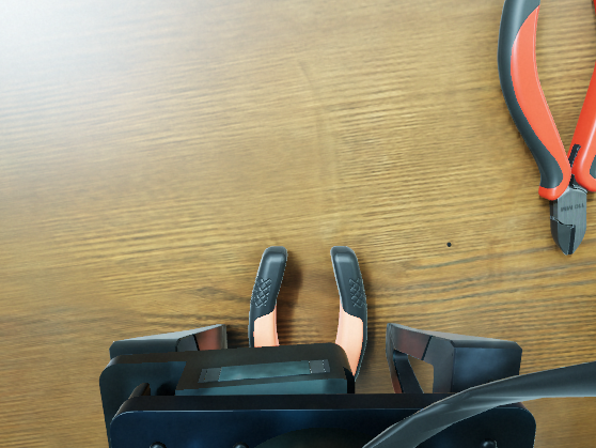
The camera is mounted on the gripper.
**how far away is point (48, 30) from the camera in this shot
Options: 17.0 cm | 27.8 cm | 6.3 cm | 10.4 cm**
17.0 cm

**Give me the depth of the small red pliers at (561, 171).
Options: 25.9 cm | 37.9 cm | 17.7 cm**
17.7 cm

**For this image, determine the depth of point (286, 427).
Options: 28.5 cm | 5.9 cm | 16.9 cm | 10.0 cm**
10.0 cm

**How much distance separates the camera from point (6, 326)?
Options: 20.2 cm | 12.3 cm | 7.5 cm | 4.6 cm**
20.2 cm

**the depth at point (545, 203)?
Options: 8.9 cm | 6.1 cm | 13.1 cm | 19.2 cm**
19.2 cm

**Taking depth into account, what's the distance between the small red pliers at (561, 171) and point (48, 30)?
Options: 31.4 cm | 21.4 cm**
21.4 cm

